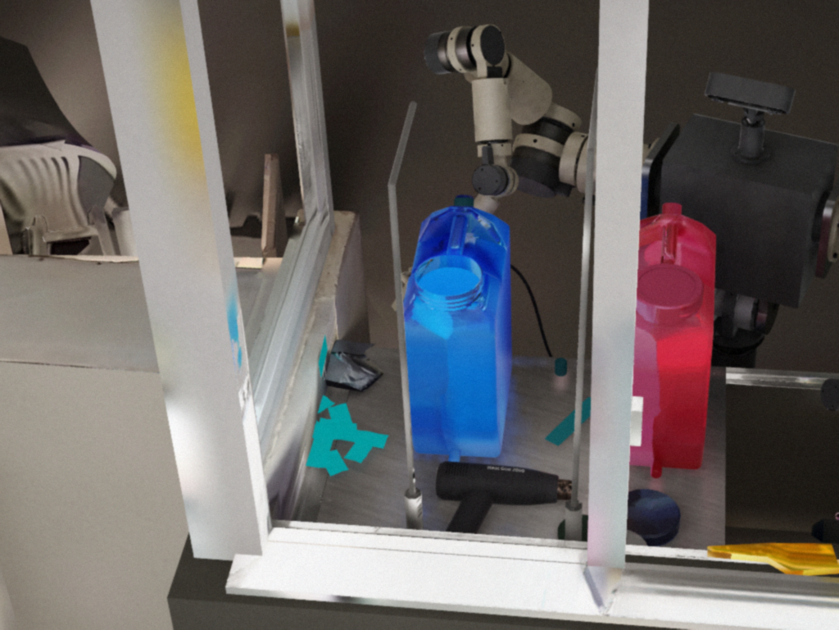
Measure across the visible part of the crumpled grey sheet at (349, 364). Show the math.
Actual size ~ 10.4 cm
Edge pixels: (328, 362), (380, 369)
Apparent size = sqrt((380 - 328)**2 + (369 - 362)**2) = 52 px
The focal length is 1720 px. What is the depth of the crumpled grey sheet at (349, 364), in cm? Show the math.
Depth = focal length * actual size / apparent size = 1720 * 10.4 / 52 = 344.0 cm
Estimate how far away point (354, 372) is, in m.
3.32
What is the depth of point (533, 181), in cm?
336.8
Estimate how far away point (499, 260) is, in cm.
302.4
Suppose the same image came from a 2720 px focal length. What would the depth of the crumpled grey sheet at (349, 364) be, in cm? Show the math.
Depth = focal length * actual size / apparent size = 2720 * 10.4 / 52 = 544.0 cm
